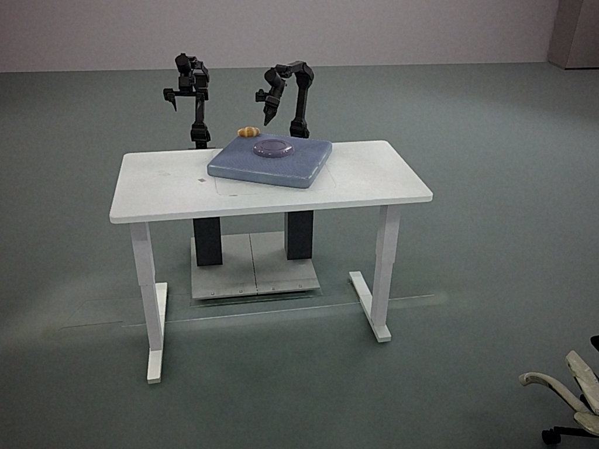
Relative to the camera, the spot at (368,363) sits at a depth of 2.4 m.
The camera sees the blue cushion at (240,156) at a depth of 2.3 m.
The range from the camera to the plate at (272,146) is 2.3 m.
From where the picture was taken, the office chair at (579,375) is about 1.7 m away.
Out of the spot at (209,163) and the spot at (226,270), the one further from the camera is the spot at (226,270).
